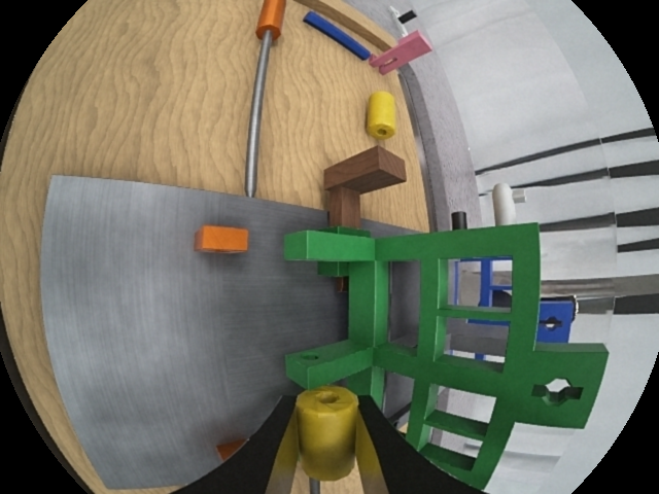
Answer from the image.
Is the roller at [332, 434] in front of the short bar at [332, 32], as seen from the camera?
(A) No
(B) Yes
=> (B)
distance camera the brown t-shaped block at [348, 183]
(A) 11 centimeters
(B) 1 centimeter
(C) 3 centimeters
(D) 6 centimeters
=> (A)
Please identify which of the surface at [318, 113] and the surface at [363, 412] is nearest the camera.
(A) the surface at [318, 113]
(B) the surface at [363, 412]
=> (B)
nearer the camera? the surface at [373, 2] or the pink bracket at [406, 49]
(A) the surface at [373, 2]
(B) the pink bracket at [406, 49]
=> (B)
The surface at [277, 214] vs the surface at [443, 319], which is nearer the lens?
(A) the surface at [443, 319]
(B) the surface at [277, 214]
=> (A)
